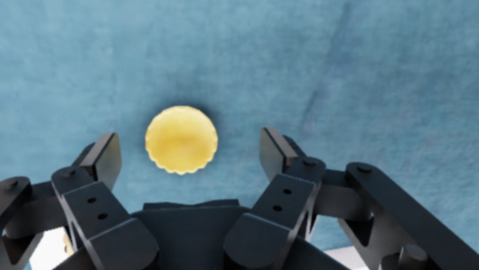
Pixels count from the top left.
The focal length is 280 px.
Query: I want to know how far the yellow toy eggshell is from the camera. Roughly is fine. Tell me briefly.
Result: Around 19 cm.
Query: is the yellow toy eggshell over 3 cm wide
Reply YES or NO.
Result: YES
